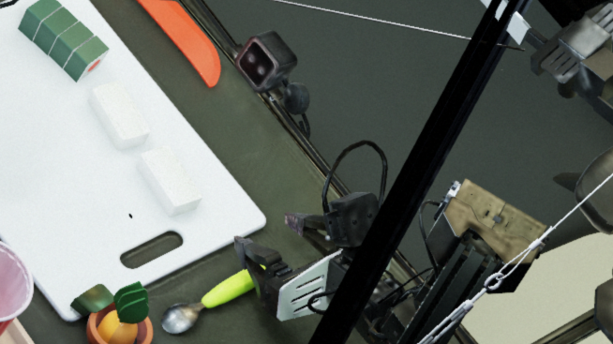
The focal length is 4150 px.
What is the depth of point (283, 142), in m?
4.45
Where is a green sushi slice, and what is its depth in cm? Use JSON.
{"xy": [67, 39], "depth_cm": 438.2}
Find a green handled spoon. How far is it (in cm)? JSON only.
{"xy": [231, 287], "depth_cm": 428.6}
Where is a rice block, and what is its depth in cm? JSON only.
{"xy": [162, 185], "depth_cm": 432.4}
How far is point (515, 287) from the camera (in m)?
3.86
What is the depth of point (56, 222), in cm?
428.1
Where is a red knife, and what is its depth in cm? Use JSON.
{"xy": [175, 21], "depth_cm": 450.0}
